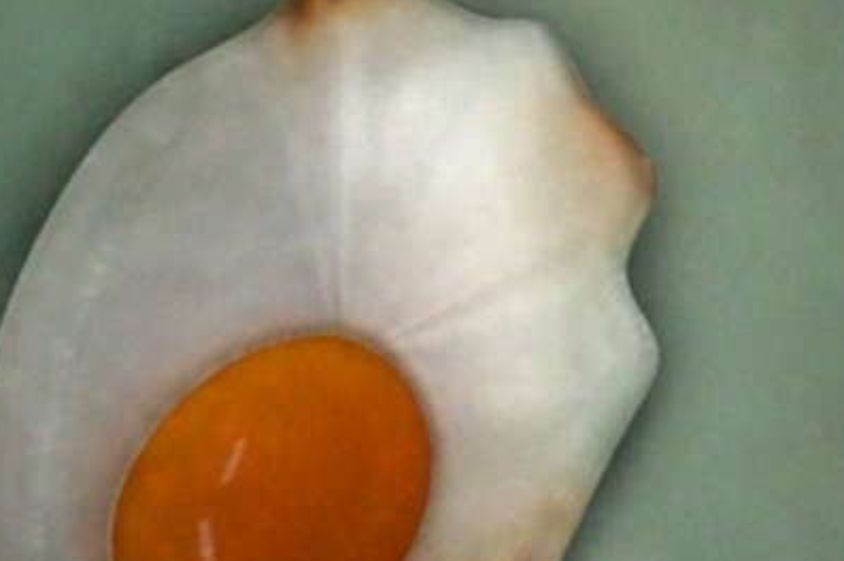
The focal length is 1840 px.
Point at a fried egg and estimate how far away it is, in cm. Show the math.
Location: (436, 375)
Edge pixels: (31, 250), (573, 531)
Span in the image = √((573 - 31)² + (531 - 250)²) = 611 px
True span ≈ 7.0 cm
Depth = focal length × true span / span in the image = 1840 × 7.0 / 611 = 21.1 cm
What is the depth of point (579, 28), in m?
0.21
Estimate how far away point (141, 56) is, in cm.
21.2
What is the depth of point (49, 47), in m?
0.20
